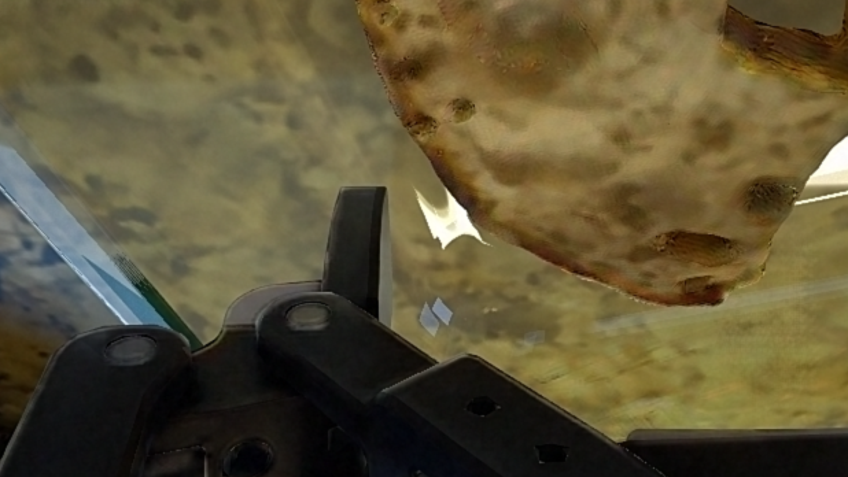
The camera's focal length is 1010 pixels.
how much sideways and how much vertical for the gripper to target the point at (4, 405)
(in cm)

I'd say 14.8 cm to the left and 8.2 cm down.

I want to know the distance between the gripper fingertips and the point at (17, 244). (in cm)

13.4 cm from the fingertips.

how far is the point at (4, 405) in front of gripper along the direction its pointing
(in cm)

The point at (4, 405): 6.5 cm.

